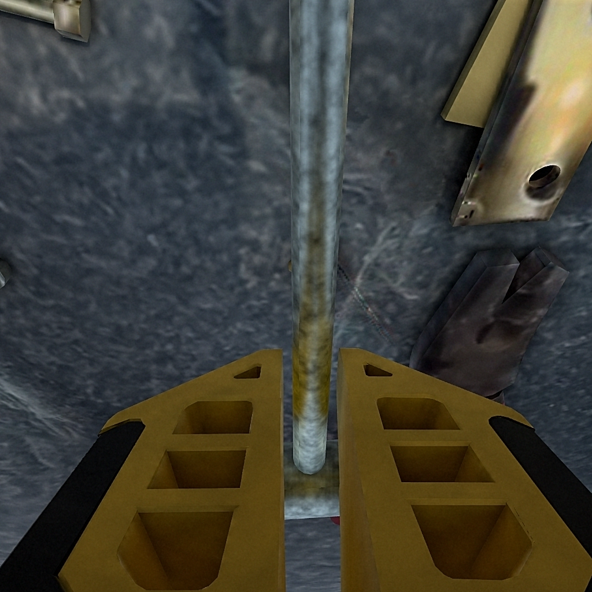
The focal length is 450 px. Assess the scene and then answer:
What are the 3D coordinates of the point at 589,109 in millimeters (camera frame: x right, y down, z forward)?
(71, -45, 109)

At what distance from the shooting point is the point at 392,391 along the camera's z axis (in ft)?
0.242

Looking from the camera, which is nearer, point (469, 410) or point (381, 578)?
point (381, 578)

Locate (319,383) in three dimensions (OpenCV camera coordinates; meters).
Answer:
(0.005, 0.017, 0.086)

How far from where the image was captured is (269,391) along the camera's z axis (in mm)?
74

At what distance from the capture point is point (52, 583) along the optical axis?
0.041 m

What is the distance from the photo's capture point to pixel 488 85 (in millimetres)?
108

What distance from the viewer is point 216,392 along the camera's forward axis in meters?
0.074

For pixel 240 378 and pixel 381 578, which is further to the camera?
pixel 240 378

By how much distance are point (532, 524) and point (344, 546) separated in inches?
1.52

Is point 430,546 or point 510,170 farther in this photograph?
point 510,170

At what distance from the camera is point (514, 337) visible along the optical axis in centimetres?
15.8

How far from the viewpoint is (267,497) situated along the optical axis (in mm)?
51

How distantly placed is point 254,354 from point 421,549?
0.165ft

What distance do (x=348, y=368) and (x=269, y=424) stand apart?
0.022 meters

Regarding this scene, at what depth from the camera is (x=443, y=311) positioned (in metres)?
0.156

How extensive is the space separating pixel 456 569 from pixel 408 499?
2.0 centimetres
